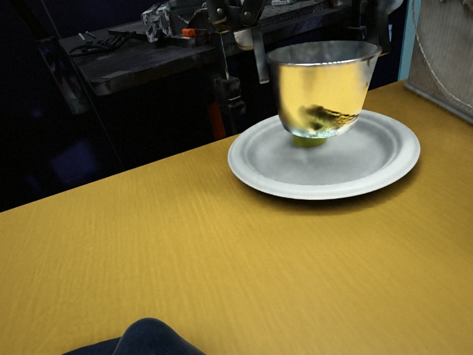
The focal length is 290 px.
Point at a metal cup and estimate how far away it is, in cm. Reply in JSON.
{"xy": [318, 81], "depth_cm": 18.3}
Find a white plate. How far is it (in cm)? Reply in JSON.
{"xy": [383, 162], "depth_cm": 25.5}
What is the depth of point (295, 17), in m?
0.476
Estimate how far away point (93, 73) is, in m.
0.388
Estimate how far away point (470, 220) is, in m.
0.193
